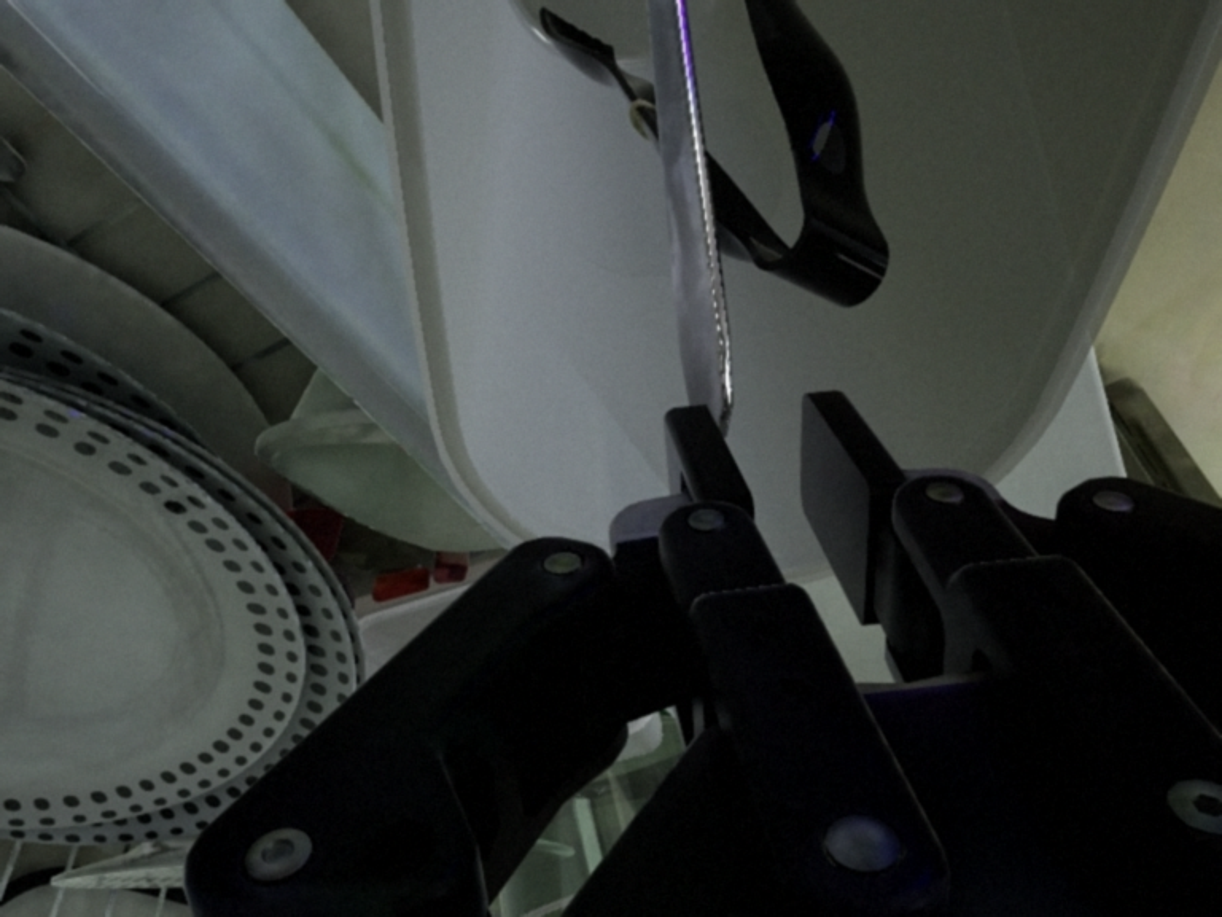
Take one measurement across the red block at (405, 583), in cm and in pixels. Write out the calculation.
True size ≈ 2.6 cm
Opposite edges: (372, 589), (429, 579)
Size in the image = √((429 − 372)² + (589 − 579)²) = 58 px
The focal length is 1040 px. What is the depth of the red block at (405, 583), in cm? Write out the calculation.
Depth = focal length × true size ÷ size in the image = 1040 × 2.6 ÷ 58 = 46.6 cm
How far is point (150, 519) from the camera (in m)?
0.345
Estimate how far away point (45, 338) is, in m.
0.314
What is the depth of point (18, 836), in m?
0.464
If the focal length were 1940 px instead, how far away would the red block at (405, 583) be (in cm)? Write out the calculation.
Depth = focal length × true size ÷ size in the image = 1940 × 2.6 ÷ 58 = 87.0 cm
